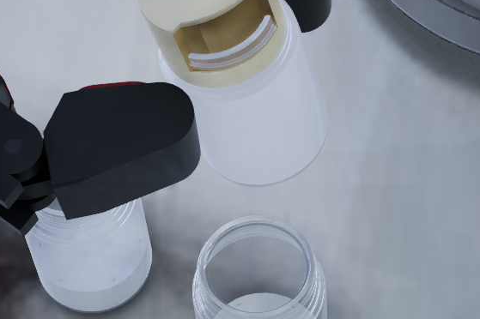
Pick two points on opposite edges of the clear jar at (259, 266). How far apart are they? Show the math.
True size ≈ 5.1 cm
Edges: (196, 266), (320, 266)
Size in the image = 320 - 196 = 124 px
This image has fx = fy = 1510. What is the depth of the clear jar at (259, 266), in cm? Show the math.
Depth = focal length × true size / size in the image = 1510 × 5.1 / 124 = 62.1 cm
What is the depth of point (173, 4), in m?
0.52
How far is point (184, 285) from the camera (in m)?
0.69
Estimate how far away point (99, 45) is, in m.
0.77
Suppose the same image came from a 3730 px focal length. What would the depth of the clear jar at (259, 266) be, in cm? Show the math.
Depth = focal length × true size / size in the image = 3730 × 5.1 / 124 = 153.4 cm
